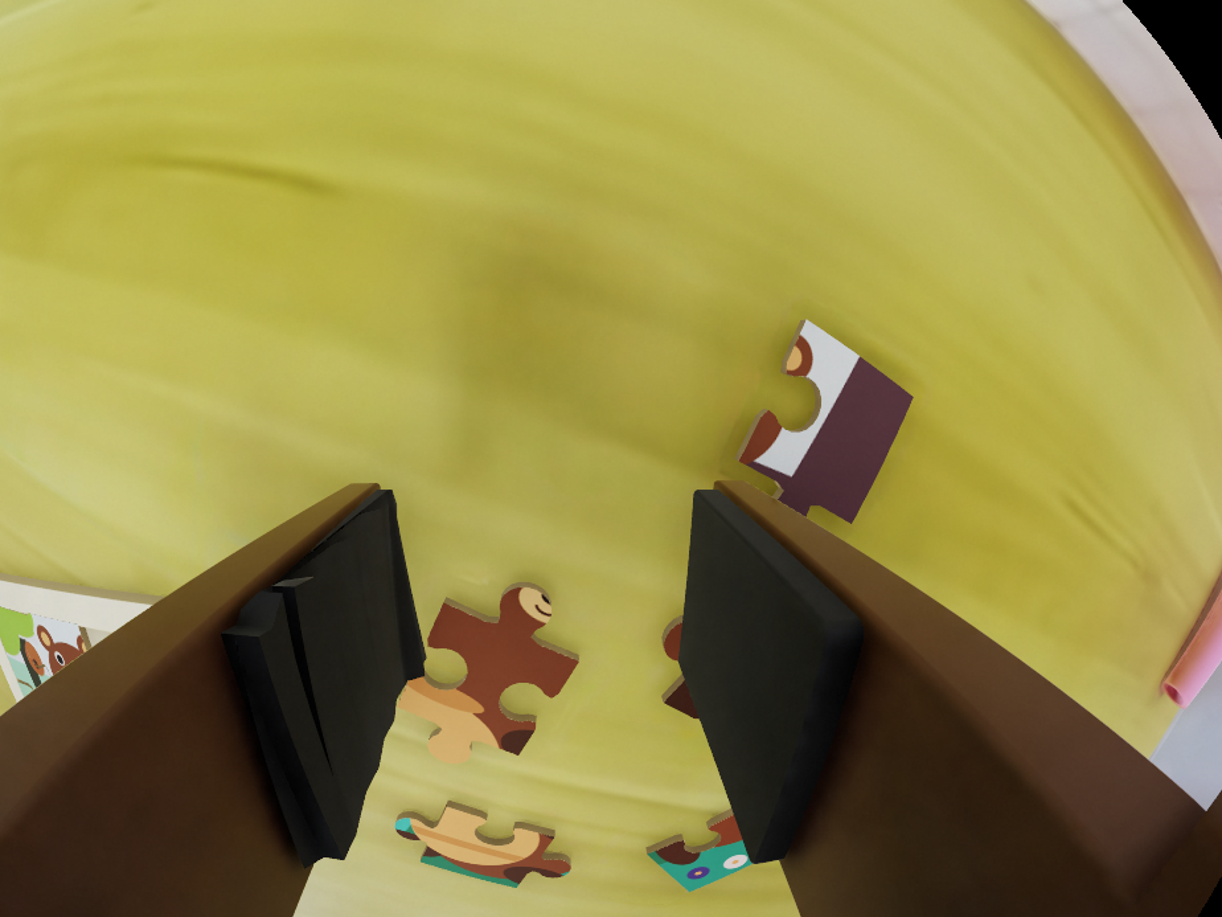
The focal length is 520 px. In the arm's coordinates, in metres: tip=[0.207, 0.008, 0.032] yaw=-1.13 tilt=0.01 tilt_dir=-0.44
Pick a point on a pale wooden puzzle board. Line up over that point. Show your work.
Pale wooden puzzle board: at (117, 610)
Going straight down, the gripper lands at: (548, 515)
Error right in the image ≈ -0.107 m
Error up in the image ≈ -0.023 m
Image right, in the arm's axes = (cos(yaw), sin(yaw)) = (cos(-1.13), sin(-1.13)) = (0.427, -0.904)
Image up, in the arm's axes = (-sin(yaw), cos(yaw)) = (0.904, 0.427)
Move = error right × image right + error up × image up = -0.107 × (0.427, -0.904) + (-0.023) × (0.904, 0.427) = (-0.066, 0.087) m
New position = tip + move = (0.207, 0.008) + (-0.066, 0.087) = (0.141, 0.095) m
Length of the move = √((-0.066)² + 0.087²) = 0.109 m
Lined up before moving (within 0.02 m)? 0.109 ≥ 0.02, so no
